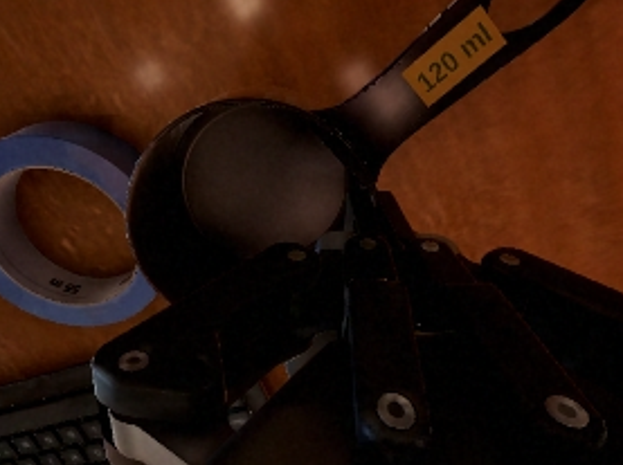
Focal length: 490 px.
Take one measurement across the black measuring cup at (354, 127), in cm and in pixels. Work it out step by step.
Real size ≈ 14.7 cm
Opposite edges: (130, 245), (570, 15)
Size in pixels = √((570 − 130)² + (245 − 15)²) = 496 px
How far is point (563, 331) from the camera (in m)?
0.120
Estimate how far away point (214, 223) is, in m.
0.201
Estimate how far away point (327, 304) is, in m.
0.122
